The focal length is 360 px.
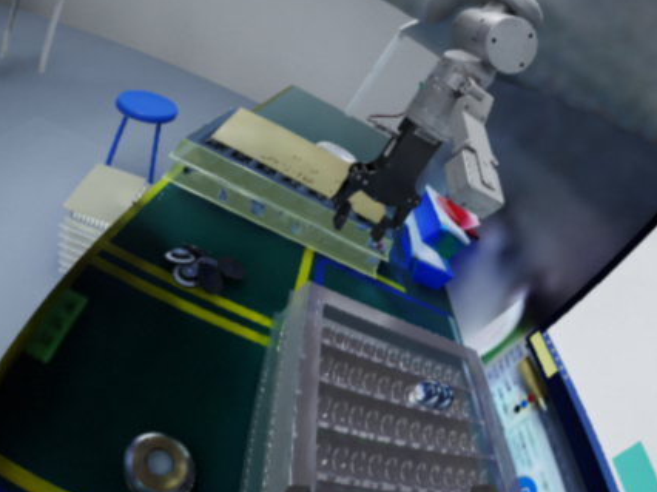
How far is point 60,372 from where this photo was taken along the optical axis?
25.4 cm

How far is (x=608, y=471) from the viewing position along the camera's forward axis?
233 mm

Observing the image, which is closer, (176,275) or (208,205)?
(176,275)

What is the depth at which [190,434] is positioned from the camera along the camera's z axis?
0.279 m

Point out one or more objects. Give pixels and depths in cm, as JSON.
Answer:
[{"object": "metallic cylinder", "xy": [158, 481], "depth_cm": 20.7}, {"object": "blue box", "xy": [440, 238], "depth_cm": 68.7}, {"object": "tan cardboard cover", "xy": [266, 133], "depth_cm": 69.6}]

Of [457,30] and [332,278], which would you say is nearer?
[457,30]

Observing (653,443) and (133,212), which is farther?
(133,212)

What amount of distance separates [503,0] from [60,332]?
20.76 inches

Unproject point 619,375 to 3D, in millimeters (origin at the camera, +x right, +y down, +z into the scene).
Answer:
(308, 137, 280)

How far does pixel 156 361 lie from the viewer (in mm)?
319

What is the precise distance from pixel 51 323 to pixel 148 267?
0.143m

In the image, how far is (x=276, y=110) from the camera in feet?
3.870

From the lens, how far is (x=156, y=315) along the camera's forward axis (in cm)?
36.1

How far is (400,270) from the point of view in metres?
0.711

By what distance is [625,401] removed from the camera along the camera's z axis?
0.846ft

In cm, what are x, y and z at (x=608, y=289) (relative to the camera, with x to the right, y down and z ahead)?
(33.8, 4.8, 34.5)

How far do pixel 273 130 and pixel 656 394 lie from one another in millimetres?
770

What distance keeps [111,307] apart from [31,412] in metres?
0.145
